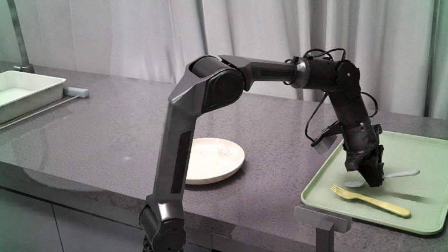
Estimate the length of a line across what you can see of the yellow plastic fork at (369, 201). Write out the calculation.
True size ≈ 15.7 cm
Edge pixels: (330, 188), (409, 214)
Apparent size = √((409 − 330)² + (214 − 188)²) = 83 px
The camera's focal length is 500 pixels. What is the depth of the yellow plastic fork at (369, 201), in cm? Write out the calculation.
Distance from the camera = focal length × true size / apparent size = 500 × 15.7 / 83 = 94.6 cm
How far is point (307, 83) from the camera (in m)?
0.892
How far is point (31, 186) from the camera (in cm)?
126.8
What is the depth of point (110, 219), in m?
1.169
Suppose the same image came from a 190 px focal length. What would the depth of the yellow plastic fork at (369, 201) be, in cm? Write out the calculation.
Distance from the camera = focal length × true size / apparent size = 190 × 15.7 / 83 = 35.9 cm
